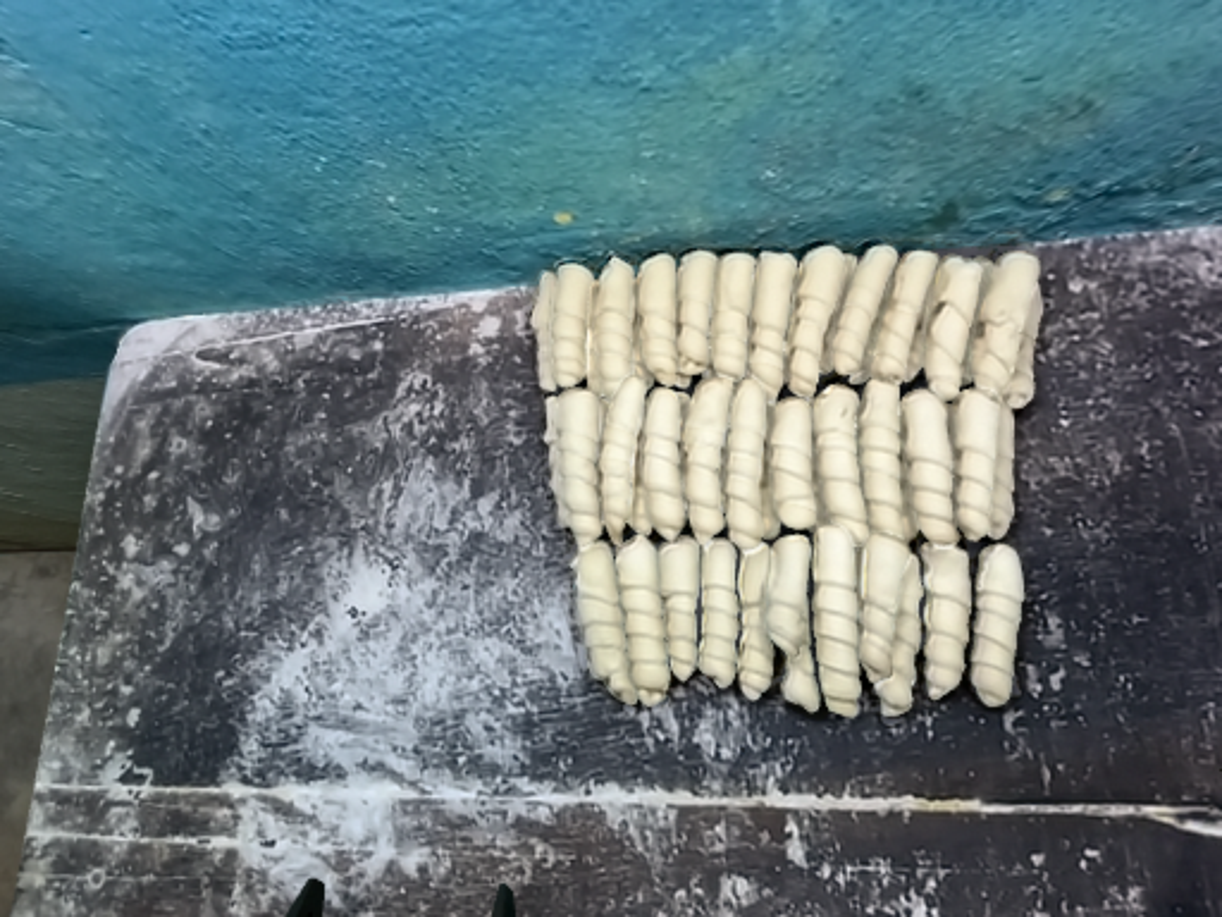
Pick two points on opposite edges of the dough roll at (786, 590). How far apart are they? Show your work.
Real span ≈ 6.3 cm
Endpoints: (780, 648), (792, 534)
Span in the image = √((792 - 780)² + (648 - 534)²) = 115 px
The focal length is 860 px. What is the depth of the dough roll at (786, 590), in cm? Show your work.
Distance from the camera = focal length × real span / span in the image = 860 × 6.3 / 115 = 47.1 cm
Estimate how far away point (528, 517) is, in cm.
54.8
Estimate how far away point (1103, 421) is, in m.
0.501
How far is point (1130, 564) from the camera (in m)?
0.476
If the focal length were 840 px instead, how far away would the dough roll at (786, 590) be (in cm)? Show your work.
Distance from the camera = focal length × real span / span in the image = 840 × 6.3 / 115 = 46.0 cm
